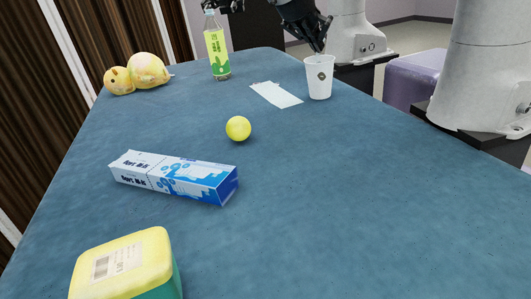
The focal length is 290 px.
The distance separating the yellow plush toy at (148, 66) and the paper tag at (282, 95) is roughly 18.6 in.
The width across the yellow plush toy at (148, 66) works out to 4.2 in.
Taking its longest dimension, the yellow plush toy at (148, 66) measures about 7.8 in.
